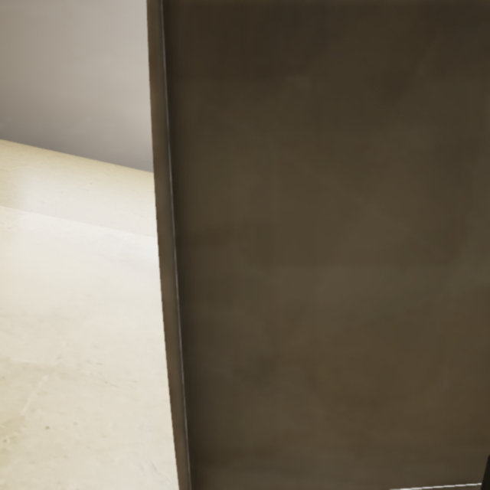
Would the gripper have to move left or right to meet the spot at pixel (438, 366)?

right

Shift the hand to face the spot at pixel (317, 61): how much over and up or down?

right: 2.4cm, up: 7.4cm

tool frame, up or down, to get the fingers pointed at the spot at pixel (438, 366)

down

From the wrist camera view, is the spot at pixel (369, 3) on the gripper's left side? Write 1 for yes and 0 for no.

0

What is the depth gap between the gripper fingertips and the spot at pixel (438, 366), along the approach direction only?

around 7.7cm

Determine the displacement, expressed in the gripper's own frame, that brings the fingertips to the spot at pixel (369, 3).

right: 3.8cm, up: 9.0cm, forward: 8.0cm

